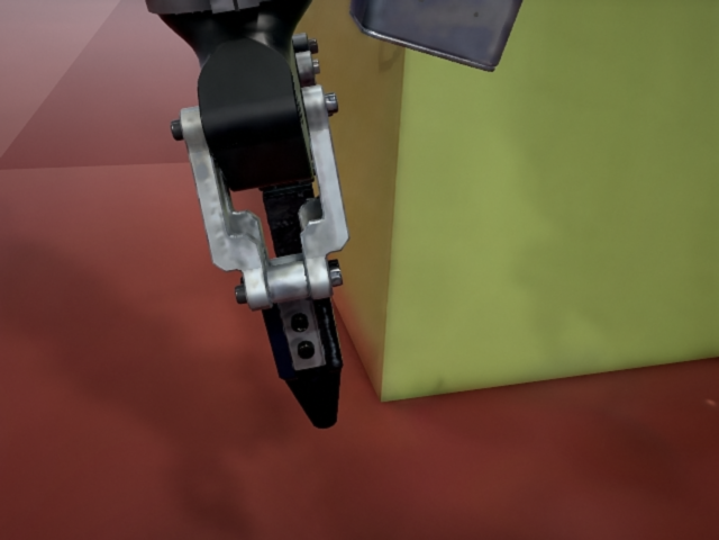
**Question:** Compute the depth of point (601,105) in camera coordinates. Give it in centimetres. Return JSON.
**Answer:** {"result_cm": 47.7}

**Question:** Compute the depth of point (672,138) in camera coordinates. Give it in centimetres. Return JSON.
**Answer:** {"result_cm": 50.7}

**Question:** Compute the depth of point (29,153) in camera coordinates. Give it in centimetres. Return JSON.
**Answer:** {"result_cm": 112.8}

**Question:** Compute the depth of point (278,529) in camera coordinates. Give it in centimetres. Return JSON.
**Answer:** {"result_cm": 43.1}

**Question:** Compute the depth of point (317,10) in camera coordinates. Give it in centimetres. Return JSON.
**Answer:** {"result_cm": 66.8}

**Question:** Compute the depth of point (680,223) in camera coordinates. Give it in centimetres. Return JSON.
**Answer:** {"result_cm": 54.8}

**Question:** Less than 90 centimetres between the lens and point (360,221)? Return JSON.
**Answer:** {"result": true}

**Question:** Roughly how far is point (672,138) from point (317,10) in the actual scene? Give it in centimetres. Return JSON.
**Answer:** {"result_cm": 37.2}

